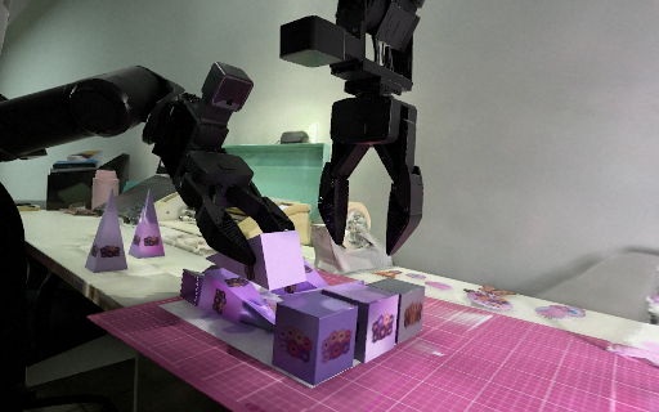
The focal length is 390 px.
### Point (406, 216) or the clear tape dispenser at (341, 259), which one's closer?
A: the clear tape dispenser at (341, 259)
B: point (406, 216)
B

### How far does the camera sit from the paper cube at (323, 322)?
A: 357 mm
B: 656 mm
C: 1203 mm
A

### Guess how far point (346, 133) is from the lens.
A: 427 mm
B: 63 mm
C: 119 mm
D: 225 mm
A

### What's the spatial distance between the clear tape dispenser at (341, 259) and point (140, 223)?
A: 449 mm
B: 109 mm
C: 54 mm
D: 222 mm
A

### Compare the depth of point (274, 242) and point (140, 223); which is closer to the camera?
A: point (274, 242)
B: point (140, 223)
A

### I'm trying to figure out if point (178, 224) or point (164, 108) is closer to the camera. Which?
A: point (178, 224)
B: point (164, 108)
B

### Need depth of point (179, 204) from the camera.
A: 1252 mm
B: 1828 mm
A

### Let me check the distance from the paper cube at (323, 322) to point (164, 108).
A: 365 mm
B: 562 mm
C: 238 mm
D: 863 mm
A

